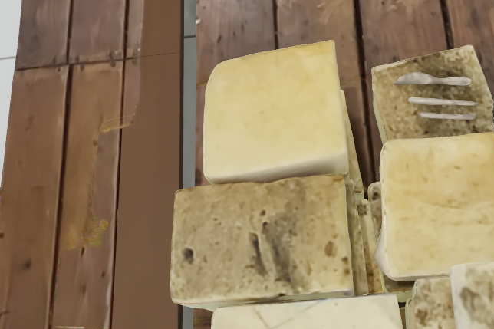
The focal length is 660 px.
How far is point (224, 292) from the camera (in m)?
0.498
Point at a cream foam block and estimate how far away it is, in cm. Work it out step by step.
Pixel: (392, 106)
Endpoints: (373, 100), (488, 87)
Size in the image = √((488 - 373)² + (100 - 87)²) = 116 px
Actual size ≈ 10.3 cm
Distance from the camera = focal length × actual size / size in the image = 660 × 10.3 / 116 = 58.6 cm
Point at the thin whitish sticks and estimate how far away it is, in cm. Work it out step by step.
Pixel: (431, 101)
Endpoints: (408, 100), (477, 104)
Size in the image = √((477 - 408)² + (104 - 100)²) = 69 px
Actual size ≈ 6.1 cm
Distance from the camera = focal length × actual size / size in the image = 660 × 6.1 / 69 = 58.3 cm
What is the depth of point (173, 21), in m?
1.125
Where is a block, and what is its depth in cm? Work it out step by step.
Pixel: (239, 224)
Endpoints: (171, 250), (349, 234)
Size in the image = √((349 - 171)² + (250 - 234)²) = 179 px
Actual size ≈ 14.0 cm
Distance from the camera = focal length × actual size / size in the image = 660 × 14.0 / 179 = 51.6 cm
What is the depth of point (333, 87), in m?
0.555
